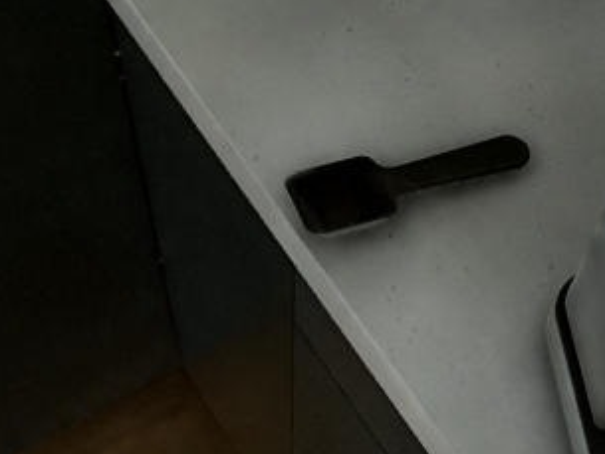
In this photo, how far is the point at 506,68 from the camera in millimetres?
740

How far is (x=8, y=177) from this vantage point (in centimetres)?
100.5

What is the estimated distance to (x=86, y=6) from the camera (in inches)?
35.31

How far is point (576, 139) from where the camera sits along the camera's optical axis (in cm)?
71.3

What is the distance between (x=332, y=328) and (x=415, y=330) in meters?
0.141

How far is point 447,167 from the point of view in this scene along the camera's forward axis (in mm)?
690

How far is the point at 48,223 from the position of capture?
109.0 cm

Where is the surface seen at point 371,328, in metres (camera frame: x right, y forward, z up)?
(0.038, 0.649, -0.056)

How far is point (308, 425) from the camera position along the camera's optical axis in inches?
39.28

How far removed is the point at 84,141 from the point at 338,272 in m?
0.426

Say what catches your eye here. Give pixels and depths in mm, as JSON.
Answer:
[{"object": "black scoop", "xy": [318, 189], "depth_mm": 679}]

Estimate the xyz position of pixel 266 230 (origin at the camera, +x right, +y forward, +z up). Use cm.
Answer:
(-2.4, 81.4, -0.3)

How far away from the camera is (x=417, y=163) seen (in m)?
0.684

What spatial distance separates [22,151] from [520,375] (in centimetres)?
51.7
